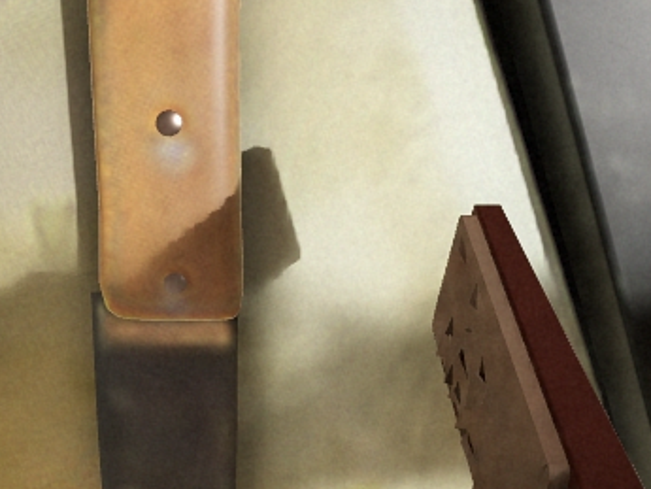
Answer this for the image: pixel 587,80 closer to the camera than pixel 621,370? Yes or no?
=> Yes.
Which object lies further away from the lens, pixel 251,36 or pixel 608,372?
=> Pixel 608,372, I'd say.
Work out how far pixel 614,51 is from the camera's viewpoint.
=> Close to 0.14 m.
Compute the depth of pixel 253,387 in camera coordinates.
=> Maybe 0.16 m.
